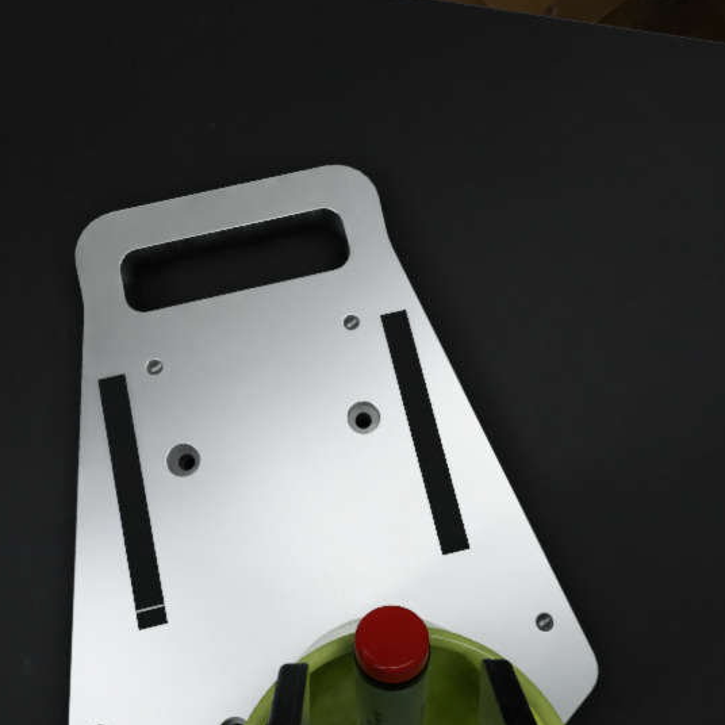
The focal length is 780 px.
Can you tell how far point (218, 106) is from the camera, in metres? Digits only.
0.357
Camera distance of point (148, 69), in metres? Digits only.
0.362
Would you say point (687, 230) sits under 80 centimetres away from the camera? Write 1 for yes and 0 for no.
1
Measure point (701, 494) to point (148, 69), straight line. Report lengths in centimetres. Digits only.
30.5
